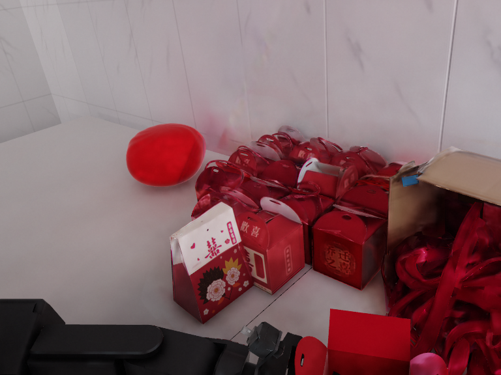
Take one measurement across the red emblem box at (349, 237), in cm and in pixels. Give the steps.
Actual size: about 13.0 cm
Edges: (348, 285), (350, 207)
Size in the image = sqrt((350 - 348)^2 + (285 - 207)^2) = 78 px
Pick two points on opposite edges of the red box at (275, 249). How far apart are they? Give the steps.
Actual size: about 13.5 cm
Edges: (260, 211), (288, 281)
Size in the image = sqrt((288 - 260)^2 + (281 - 211)^2) = 75 px
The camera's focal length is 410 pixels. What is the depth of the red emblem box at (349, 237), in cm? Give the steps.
Depth = focal length * actual size / size in the image = 410 * 13.0 / 78 = 68.3 cm
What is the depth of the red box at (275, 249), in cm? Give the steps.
Depth = focal length * actual size / size in the image = 410 * 13.5 / 75 = 73.8 cm
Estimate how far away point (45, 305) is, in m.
0.521
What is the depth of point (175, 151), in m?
1.024
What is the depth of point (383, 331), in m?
0.453
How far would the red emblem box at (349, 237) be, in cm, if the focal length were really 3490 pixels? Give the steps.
Depth = focal length * actual size / size in the image = 3490 * 13.0 / 78 = 581.7 cm
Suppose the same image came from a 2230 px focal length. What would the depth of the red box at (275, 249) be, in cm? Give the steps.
Depth = focal length * actual size / size in the image = 2230 * 13.5 / 75 = 401.4 cm
